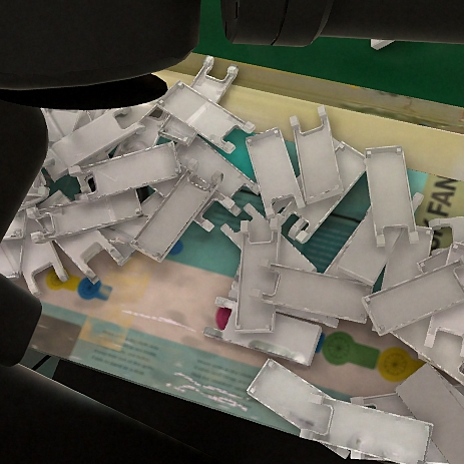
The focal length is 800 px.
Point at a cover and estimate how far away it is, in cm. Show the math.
Location: (379, 433)
Edge pixels: (361, 452), (372, 409)
Span in pixels = √((372 - 361)² + (452 - 409)²) = 44 px
True span ≈ 3.7 cm
Distance from the camera = focal length · true span / span in pixels = 800 · 3.7 / 44 = 67.3 cm
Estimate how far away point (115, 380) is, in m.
1.260
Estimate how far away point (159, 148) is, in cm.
80.7
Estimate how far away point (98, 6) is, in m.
0.234
